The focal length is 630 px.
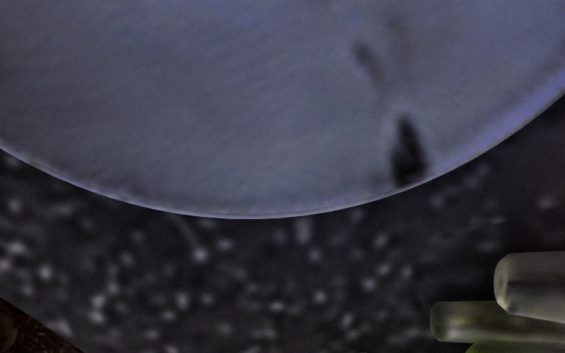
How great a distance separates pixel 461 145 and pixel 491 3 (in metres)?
0.02

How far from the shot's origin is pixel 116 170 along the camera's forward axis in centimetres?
8.6

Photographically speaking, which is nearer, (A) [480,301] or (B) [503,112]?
(B) [503,112]

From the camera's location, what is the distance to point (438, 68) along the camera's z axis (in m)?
0.09

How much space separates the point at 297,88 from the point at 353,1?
1.4 centimetres

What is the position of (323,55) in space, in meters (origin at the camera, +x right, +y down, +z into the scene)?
(0.006, -0.017, 0.088)

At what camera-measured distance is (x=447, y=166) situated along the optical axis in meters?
0.08

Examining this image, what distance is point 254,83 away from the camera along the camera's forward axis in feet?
0.29

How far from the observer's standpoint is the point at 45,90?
84mm

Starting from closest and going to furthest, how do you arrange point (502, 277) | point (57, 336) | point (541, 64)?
point (541, 64) → point (502, 277) → point (57, 336)

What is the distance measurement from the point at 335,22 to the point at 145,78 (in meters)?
0.03

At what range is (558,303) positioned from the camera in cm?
10.3

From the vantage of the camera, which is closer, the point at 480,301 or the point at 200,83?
the point at 200,83

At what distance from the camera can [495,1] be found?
82 millimetres

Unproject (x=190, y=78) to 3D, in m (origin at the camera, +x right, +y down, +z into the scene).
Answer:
(-0.013, -0.014, 0.089)

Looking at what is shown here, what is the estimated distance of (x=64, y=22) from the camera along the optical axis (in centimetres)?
8.5

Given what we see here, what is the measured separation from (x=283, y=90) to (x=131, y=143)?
2.2cm

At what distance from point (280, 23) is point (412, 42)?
0.02 meters

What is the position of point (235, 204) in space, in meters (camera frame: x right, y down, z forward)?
(-0.007, 0.004, 0.088)

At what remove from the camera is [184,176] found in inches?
3.46

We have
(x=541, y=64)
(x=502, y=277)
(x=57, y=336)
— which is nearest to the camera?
(x=541, y=64)
